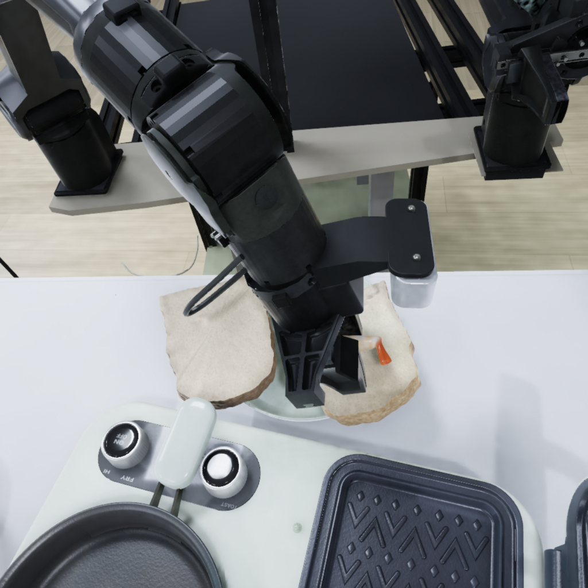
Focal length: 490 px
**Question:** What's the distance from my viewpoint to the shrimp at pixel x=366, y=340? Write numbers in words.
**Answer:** four hundred eighteen millimetres

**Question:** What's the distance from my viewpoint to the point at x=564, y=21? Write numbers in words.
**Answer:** four hundred eight millimetres

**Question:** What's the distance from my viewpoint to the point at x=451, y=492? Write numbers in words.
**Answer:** three hundred forty-four millimetres

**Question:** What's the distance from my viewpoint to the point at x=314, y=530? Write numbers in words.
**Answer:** three hundred thirty-seven millimetres

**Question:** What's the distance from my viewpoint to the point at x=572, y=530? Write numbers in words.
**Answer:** two hundred ninety-six millimetres

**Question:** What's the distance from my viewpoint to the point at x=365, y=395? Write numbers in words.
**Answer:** four hundred nine millimetres

